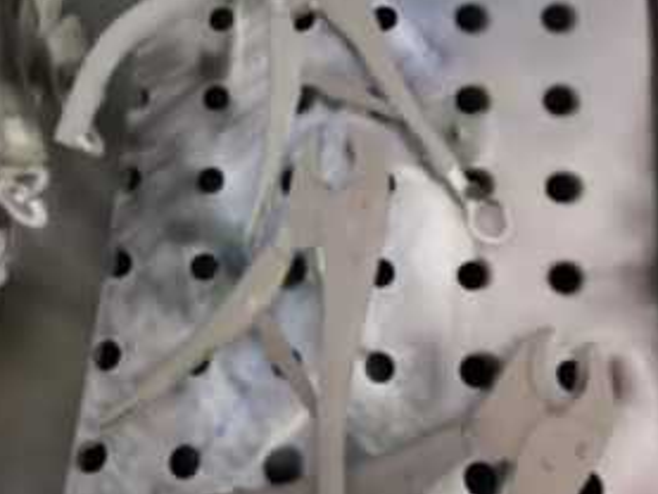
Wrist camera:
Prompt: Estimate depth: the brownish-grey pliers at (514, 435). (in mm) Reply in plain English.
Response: Roughly 200 mm.

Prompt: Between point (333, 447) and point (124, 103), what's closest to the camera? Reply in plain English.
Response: Pretty sure it's point (333, 447).

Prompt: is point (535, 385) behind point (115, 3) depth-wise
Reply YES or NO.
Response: NO

